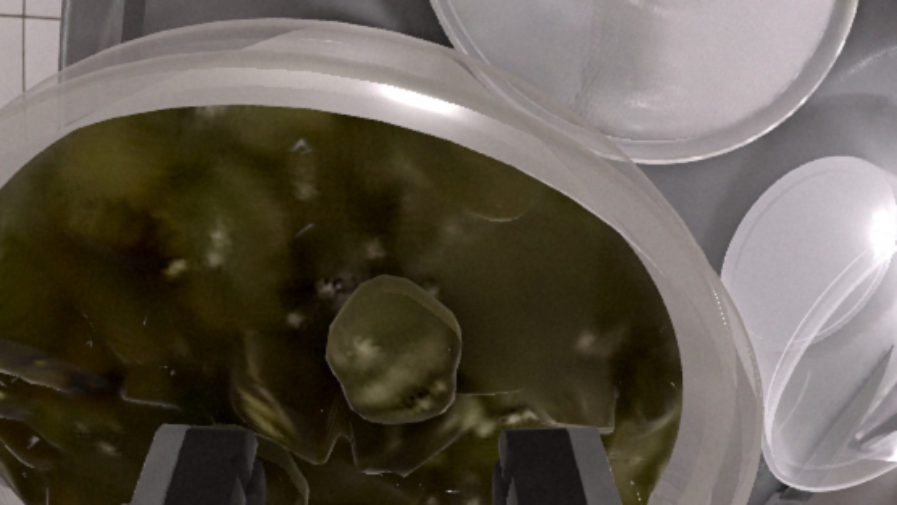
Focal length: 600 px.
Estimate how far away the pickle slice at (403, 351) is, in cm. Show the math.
Real size ≈ 2.2 cm
Edge pixels: (327, 341), (459, 359)
Apparent size = sqrt((459 - 327)^2 + (359 - 341)^2) = 133 px
Distance from the camera = focal length * real size / apparent size = 600 * 2.2 / 133 = 9.9 cm
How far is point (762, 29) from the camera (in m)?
0.19
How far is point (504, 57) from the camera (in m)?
0.21
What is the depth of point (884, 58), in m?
0.20
